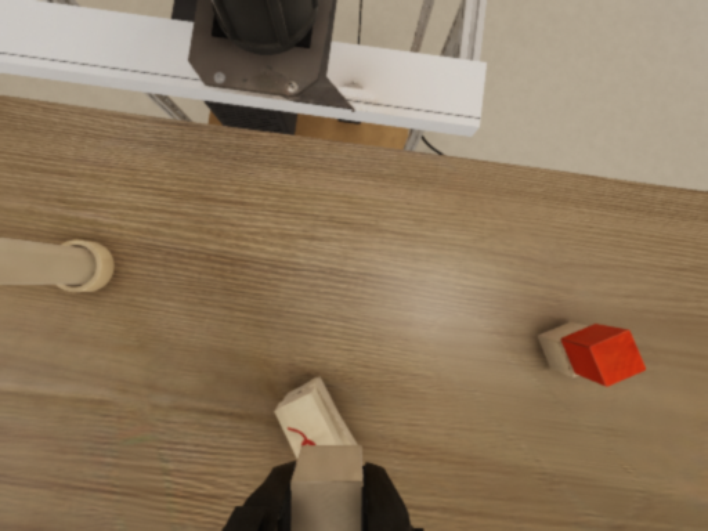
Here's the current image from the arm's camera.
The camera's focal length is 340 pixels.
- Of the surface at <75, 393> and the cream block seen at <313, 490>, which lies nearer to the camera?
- The cream block seen at <313, 490>
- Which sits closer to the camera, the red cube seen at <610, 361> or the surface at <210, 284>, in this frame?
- The red cube seen at <610, 361>
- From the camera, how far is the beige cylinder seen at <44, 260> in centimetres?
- Approximately 22.2 centimetres
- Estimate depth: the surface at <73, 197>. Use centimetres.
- Approximately 28.0 centimetres
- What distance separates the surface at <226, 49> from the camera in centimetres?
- Approximately 29.5 centimetres
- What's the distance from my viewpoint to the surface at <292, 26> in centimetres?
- Approximately 27.8 centimetres
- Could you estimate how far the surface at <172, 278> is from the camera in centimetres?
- Approximately 27.8 centimetres
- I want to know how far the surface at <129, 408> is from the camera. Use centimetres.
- Approximately 27.2 centimetres
